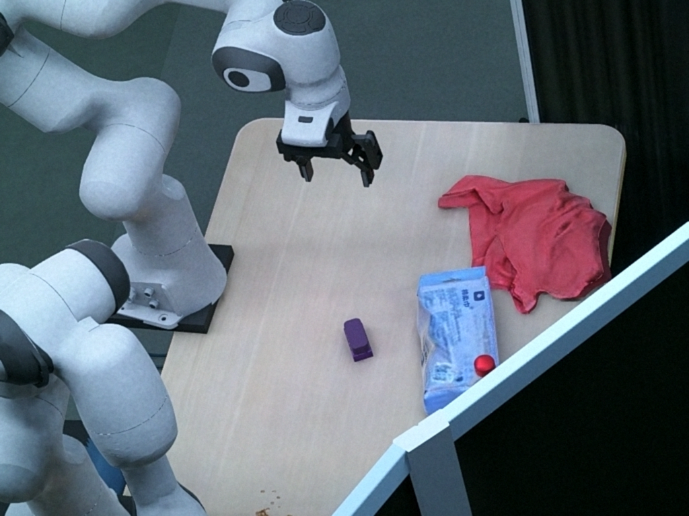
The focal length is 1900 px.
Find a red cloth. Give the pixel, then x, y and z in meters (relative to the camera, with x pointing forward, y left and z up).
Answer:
(519, 232), at (3.059, -0.281, 0.041)

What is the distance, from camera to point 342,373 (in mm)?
3012

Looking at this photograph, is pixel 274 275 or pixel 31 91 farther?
pixel 274 275

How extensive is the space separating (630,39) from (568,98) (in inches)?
8.01

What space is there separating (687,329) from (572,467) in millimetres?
167

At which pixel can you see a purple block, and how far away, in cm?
[359,347], 299.8 cm

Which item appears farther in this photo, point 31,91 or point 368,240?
point 368,240

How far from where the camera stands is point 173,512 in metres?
2.498

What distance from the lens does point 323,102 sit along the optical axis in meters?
2.670

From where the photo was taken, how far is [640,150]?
10.851 ft

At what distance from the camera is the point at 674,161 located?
130.25 inches

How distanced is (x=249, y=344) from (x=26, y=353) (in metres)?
0.846

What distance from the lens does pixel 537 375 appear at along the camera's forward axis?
1.586m

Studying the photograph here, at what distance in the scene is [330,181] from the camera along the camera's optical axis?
3283 millimetres

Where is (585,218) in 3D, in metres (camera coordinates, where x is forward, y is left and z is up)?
(3.051, -0.387, 0.063)

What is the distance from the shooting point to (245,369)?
3052 mm

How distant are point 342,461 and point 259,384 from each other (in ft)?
0.694

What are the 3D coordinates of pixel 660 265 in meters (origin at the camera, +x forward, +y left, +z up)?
(1.611, -0.268, -0.006)

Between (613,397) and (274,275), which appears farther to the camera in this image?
(274,275)
